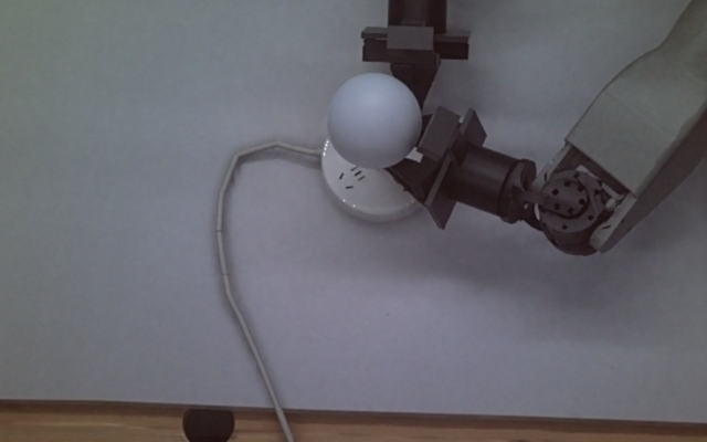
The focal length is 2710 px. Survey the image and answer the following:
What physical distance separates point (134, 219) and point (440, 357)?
0.331 m

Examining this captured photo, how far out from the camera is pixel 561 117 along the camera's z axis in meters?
2.654

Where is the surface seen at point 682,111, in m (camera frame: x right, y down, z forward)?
(0.298, -0.100, 2.455)

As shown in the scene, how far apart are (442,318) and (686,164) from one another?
286 mm

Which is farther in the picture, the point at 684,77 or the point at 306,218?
the point at 306,218

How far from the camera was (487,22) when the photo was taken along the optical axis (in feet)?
8.815

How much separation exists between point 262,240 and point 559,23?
365 millimetres

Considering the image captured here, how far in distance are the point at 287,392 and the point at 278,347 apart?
4.6cm

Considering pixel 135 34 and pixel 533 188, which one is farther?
pixel 135 34

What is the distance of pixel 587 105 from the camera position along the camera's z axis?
2656 mm

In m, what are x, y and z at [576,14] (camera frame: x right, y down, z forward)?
(0.220, -0.204, 2.683)

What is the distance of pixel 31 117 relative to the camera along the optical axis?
2.691 metres

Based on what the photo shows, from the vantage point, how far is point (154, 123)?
2.680 metres

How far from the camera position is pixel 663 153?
8.036 ft

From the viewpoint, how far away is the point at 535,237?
103.21 inches

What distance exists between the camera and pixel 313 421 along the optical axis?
2605 millimetres

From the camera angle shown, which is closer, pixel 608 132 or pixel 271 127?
pixel 608 132

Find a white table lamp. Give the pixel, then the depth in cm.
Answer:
[375,123], 245.7 cm
